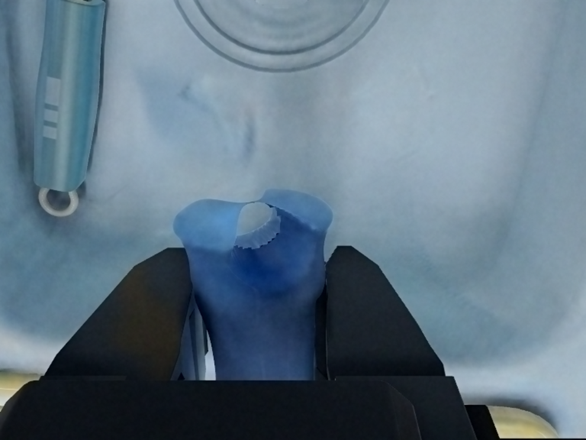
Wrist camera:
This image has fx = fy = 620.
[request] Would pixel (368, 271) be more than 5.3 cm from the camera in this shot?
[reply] yes
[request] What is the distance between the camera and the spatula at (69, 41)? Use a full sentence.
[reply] The range from the camera to the spatula at (69, 41) is 17.6 cm.
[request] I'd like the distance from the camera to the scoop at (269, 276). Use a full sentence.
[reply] The picture puts the scoop at (269, 276) at a depth of 9.2 cm.
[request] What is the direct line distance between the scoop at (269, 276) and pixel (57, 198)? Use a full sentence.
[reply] Pixel (57, 198) lies at a distance from the scoop at (269, 276) of about 14.6 cm.
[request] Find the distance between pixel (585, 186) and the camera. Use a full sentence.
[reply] Seen from the camera, pixel (585, 186) lies at a depth of 17.0 cm.
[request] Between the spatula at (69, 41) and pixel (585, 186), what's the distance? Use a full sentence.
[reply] A string stretched from the spatula at (69, 41) to pixel (585, 186) would measure 14.9 cm.
